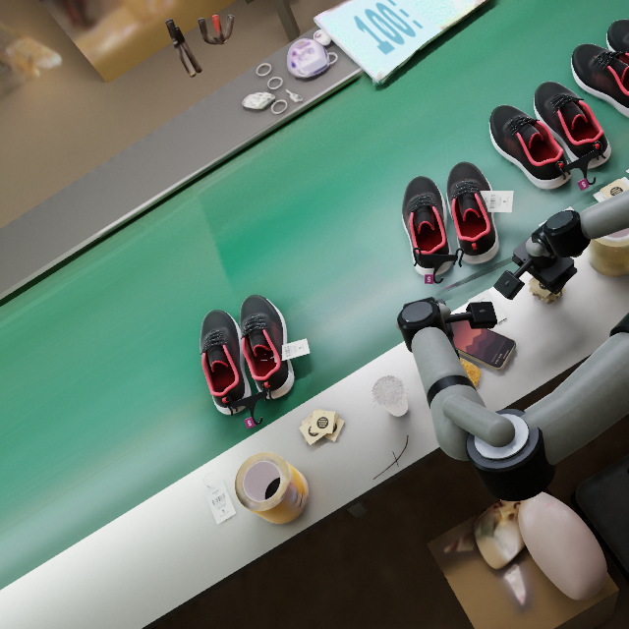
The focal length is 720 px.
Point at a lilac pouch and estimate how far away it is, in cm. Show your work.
Location: (305, 62)
Edges: (287, 66), (325, 48)
Size in the image = sqrt((325 - 287)^2 + (66 - 48)^2) = 42 px
True size ≈ 11.7 cm
Distance = focal length * true size / size in the image = 720 * 11.7 / 42 = 200.6 cm
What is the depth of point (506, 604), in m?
1.43
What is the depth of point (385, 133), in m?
1.86
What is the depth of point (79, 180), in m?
2.12
